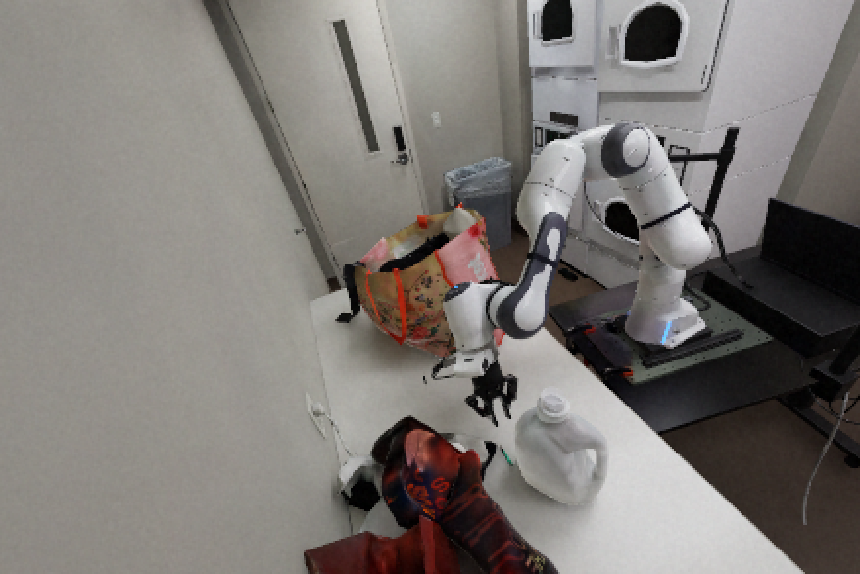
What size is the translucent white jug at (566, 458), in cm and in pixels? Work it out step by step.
Actual size ≈ 21.9 cm
Endpoints: (521, 416), (599, 489)
Size in pixels = √((599 − 521)² + (489 − 416)²) = 107 px
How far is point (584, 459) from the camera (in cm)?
75.0
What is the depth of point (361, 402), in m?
1.155
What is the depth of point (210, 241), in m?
0.674
